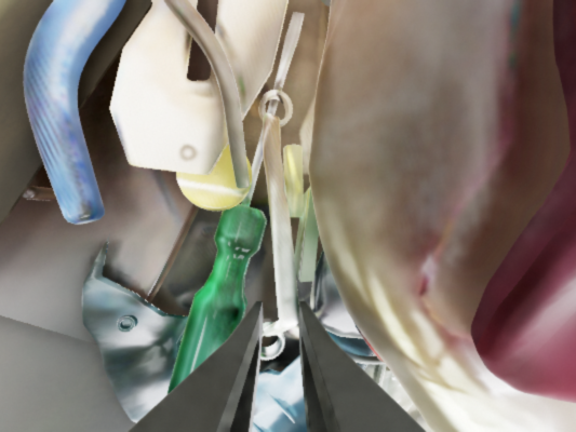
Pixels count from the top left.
Input: What's the distance between point [318, 417] and the blue handled pliers seen at [61, 158] (mm)?
Output: 127 mm
Input: Depth comparison between the blue handled pliers seen at [61, 158] and point [196, 324]: which is farther?
Output: Point [196, 324], I'd say.
Input: Which is nearer in depth, point [158, 345] or point [169, 75]?
Output: Going with point [169, 75].
Input: Tell me how far it is between point [158, 345] and the steel ring spanner seen at [273, 157]. In mm, please.
Output: It comes to 115 mm.
Input: I want to know how far point [318, 417] is from the camera. In mm, please.
Output: Its depth is about 74 mm.
Input: Estimate the real-world distance between point [196, 324] and point [332, 108]. In mm, please.
Output: That's roughly 111 mm.
